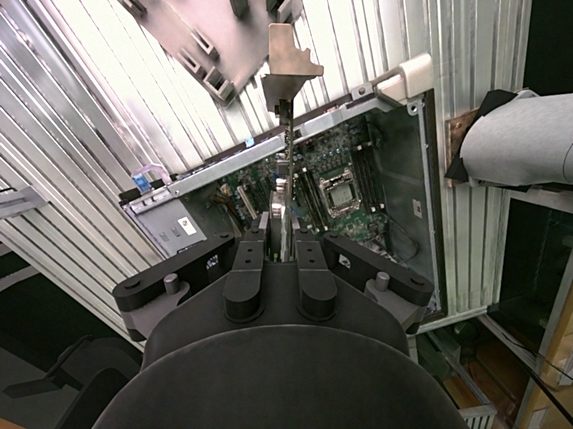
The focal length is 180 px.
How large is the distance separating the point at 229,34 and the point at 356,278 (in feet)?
1.366

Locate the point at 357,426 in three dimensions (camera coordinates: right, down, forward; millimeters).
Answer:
(8, 23, 19)

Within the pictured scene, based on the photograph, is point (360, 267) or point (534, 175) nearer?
point (360, 267)

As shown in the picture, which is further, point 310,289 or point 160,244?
point 160,244

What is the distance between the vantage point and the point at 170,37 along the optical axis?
300 mm

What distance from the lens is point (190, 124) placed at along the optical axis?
0.358 metres

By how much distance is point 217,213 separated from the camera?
1.105 feet

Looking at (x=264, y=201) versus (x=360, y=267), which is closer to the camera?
(x=360, y=267)

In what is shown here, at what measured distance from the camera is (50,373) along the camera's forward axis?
0.945 meters

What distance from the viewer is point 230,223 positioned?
0.375 meters

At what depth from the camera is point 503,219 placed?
19.35 inches

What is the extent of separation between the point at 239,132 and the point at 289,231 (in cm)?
31.2

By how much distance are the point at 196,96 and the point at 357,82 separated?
308 mm

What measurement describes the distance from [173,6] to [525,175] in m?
0.644

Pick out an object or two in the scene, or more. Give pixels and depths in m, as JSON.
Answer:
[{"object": "silver cpu", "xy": [343, 198], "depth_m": 0.404}, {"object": "gpu", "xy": [286, 72], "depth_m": 0.065}]

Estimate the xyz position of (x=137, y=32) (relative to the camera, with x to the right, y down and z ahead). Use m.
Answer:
(-0.248, -0.303, 0.301)

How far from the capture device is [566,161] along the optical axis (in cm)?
25.5

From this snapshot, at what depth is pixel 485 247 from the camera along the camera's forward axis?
527 mm
